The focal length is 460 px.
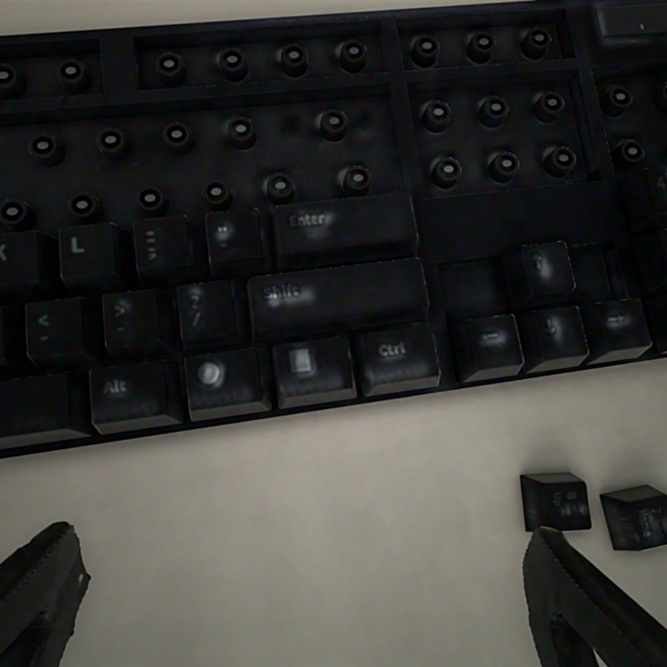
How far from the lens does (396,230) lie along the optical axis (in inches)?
5.16

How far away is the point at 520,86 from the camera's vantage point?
157 mm

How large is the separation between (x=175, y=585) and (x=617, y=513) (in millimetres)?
135

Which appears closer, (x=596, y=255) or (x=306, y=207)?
(x=306, y=207)

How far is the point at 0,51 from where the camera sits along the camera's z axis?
0.14m

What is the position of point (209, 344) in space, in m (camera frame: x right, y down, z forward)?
(-0.034, 0.003, 0.129)

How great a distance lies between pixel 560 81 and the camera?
0.16 m

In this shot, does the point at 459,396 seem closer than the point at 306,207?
No

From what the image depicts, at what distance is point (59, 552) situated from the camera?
0.08 meters

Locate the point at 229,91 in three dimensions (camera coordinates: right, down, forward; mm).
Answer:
(-32, -74, 142)

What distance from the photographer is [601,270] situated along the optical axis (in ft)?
0.50

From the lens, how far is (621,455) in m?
0.15

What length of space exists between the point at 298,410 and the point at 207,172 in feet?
0.26

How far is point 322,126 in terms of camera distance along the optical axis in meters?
0.15

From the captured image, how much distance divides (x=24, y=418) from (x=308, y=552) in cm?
8.6

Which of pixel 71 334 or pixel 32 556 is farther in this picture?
pixel 71 334

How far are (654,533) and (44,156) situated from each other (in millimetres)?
213
